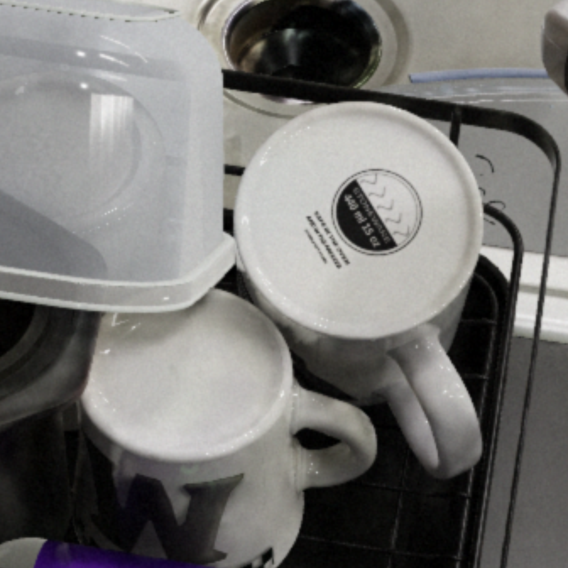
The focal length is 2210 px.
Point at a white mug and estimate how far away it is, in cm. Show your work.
Location: (367, 249)
Opposite edges: (238, 289), (468, 291)
Span in the image = sqrt((468 - 238)^2 + (291 - 289)^2) = 230 px
Physical span ≈ 8.3 cm
Distance from the camera = focal length * physical span / span in the image = 2210 * 8.3 / 230 = 79.8 cm
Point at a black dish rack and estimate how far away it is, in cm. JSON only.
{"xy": [239, 80], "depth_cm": 84.4}
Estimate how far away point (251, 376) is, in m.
0.75
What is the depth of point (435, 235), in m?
0.75
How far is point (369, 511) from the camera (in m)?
0.85
